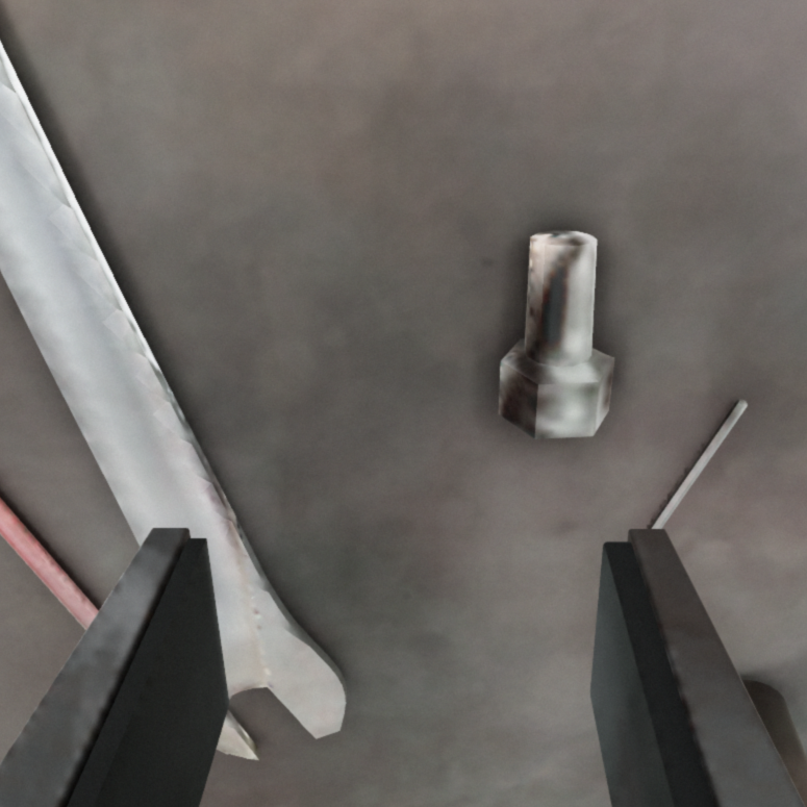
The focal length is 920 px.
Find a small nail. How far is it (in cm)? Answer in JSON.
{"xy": [669, 505], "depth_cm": 15.3}
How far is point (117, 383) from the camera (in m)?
0.14
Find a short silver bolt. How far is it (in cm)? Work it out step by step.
Location: (558, 378)
Edges: (553, 438), (563, 230)
Apparent size = √((563 − 553)² + (438 − 230)²) = 208 px
True size ≈ 2.9 cm
Distance = focal length × true size / apparent size = 920 × 2.9 / 208 = 12.8 cm
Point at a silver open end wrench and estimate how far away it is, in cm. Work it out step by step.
Location: (116, 349)
Edges: (41, 353), (129, 307)
Apparent size = √((129 − 41)² + (353 − 307)²) = 99 px
True size ≈ 1.6 cm
Distance = focal length × true size / apparent size = 920 × 1.6 / 99 = 14.9 cm
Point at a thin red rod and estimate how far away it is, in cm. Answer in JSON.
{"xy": [86, 612], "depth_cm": 16.6}
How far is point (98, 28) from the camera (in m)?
0.12
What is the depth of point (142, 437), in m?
0.14
